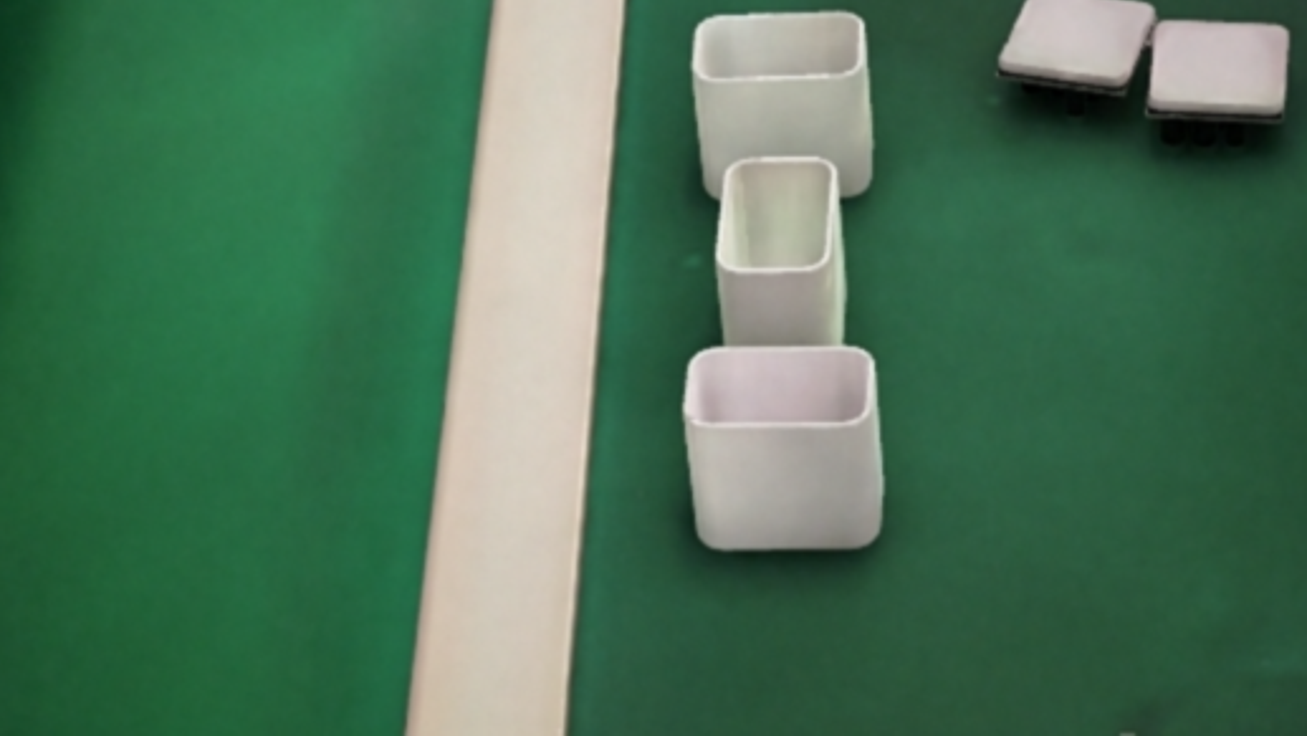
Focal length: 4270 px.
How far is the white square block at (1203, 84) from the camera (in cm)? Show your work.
Real size ≈ 3.6 cm
Endpoints: (1148, 82), (1283, 87)
Size in pixels = √((1283 − 1148)² + (87 − 82)²) = 135 px
Depth = focal length × real size / size in pixels = 4270 × 3.6 / 135 = 113.9 cm
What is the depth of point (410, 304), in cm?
112.9
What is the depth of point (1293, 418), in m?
1.07
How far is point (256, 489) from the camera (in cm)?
107.9
